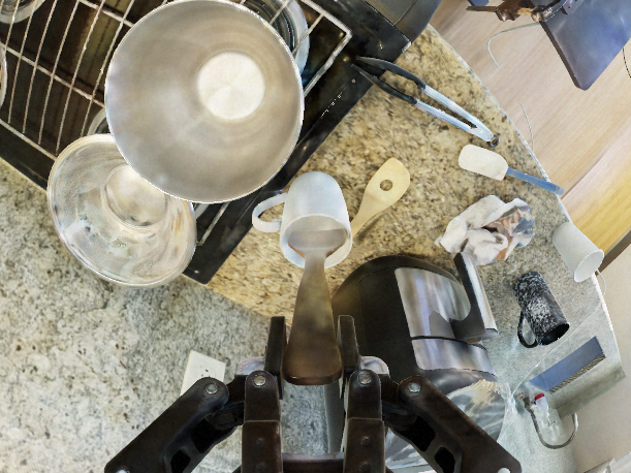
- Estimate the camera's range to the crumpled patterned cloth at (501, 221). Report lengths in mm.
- 464 mm
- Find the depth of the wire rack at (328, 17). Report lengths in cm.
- 29.7 cm
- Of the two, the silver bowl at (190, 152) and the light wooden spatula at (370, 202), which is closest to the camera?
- the silver bowl
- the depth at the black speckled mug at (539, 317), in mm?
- 534 mm
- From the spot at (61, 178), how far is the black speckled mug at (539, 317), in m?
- 0.895 m
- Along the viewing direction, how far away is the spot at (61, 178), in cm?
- 33.3 cm
